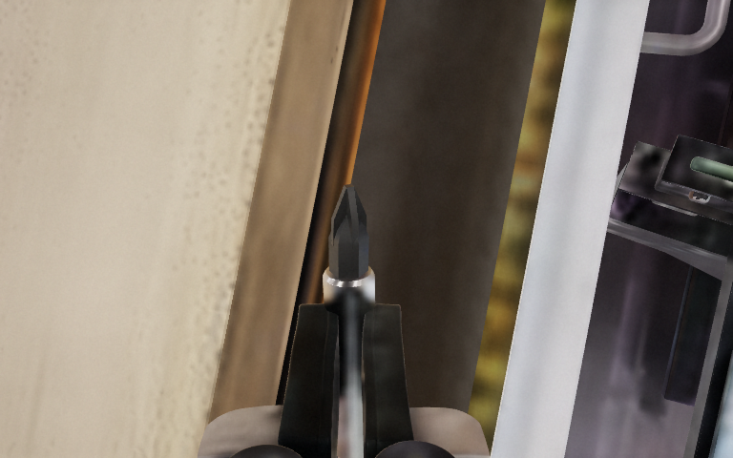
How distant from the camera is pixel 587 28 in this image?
0.172m

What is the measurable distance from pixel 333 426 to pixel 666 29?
0.972m

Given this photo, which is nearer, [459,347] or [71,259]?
[71,259]

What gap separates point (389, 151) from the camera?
29.7 cm

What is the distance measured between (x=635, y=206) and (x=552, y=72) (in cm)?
10.5

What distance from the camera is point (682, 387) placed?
31.18 inches

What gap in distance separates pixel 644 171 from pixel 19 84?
7.48 inches

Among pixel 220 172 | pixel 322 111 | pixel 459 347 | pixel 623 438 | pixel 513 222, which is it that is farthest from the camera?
pixel 623 438

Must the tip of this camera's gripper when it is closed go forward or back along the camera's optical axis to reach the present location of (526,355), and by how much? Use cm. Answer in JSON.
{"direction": "forward", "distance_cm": 4.3}

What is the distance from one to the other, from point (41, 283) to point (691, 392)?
807mm

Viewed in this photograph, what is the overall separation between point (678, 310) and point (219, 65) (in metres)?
0.883

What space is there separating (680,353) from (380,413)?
805mm

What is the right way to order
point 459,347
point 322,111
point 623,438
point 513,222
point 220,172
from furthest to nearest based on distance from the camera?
point 623,438 > point 459,347 > point 513,222 > point 322,111 > point 220,172

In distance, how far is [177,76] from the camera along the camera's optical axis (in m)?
0.150

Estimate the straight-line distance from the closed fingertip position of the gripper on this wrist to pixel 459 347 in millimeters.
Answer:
163

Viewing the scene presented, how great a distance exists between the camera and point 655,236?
28.6 centimetres

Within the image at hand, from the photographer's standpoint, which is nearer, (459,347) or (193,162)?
(193,162)

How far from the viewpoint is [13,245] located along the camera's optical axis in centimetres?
16.1

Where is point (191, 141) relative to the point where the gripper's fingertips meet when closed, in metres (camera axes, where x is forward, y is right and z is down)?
(0.020, -0.037, -0.042)

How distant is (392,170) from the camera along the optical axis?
0.296m

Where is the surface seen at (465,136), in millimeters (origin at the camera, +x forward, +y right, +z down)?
(287, 43, -40)

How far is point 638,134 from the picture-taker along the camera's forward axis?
3.024 feet

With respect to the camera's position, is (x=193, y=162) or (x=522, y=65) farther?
(x=522, y=65)

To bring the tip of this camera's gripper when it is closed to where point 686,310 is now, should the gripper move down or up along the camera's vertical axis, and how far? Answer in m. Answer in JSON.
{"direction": "down", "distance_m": 0.076}

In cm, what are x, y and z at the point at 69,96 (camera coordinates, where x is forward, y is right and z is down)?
(15.9, -7.2, -3.2)

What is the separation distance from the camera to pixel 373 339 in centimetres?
11.1

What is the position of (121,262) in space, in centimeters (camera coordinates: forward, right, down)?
(15.1, -5.6, 0.8)
